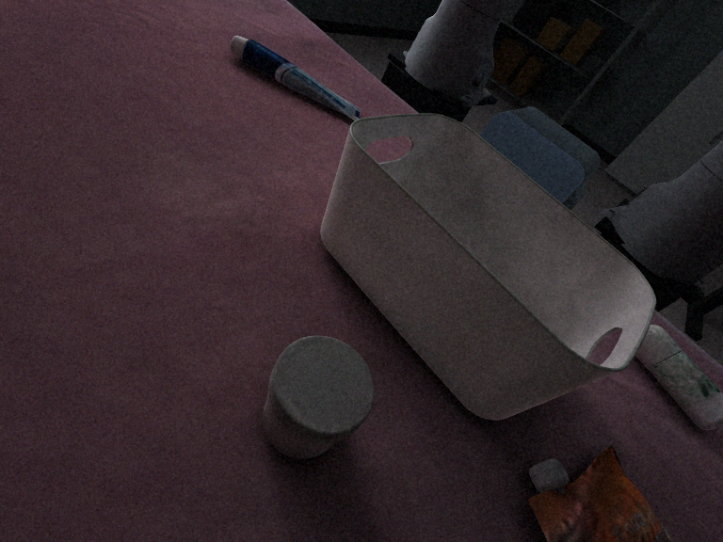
1. Which of the white basket seen at (491, 229) and the point at (446, 328) is the camera farther from?
The white basket seen at (491, 229)
2. Which is closer: the point at (659, 234), the point at (169, 199)?
The point at (169, 199)
3. What distance is the point at (382, 128) from the camera at?
324 millimeters
4. How far is the point at (5, 124) from where the picture was taken?
298 millimeters
5. Would you say the point at (376, 335) is behind the point at (436, 49), depth-wise, from the camera's view? (Y/N)
N
